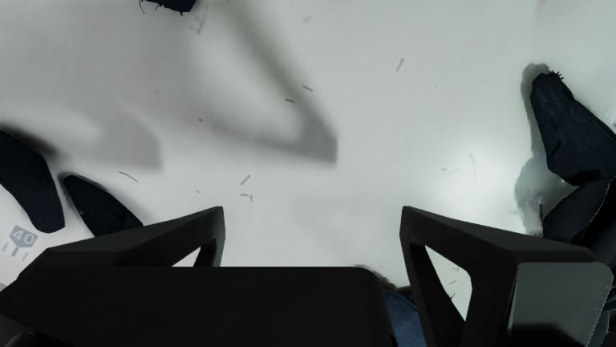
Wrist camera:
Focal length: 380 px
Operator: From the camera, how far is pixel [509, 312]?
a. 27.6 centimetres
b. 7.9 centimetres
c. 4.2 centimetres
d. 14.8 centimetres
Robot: b
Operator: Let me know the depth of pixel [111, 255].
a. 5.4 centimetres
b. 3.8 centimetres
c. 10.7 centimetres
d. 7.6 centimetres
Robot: d
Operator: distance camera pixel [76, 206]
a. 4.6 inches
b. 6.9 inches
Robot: b
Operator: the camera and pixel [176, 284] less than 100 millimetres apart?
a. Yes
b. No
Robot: a
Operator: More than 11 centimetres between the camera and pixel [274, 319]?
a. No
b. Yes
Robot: a
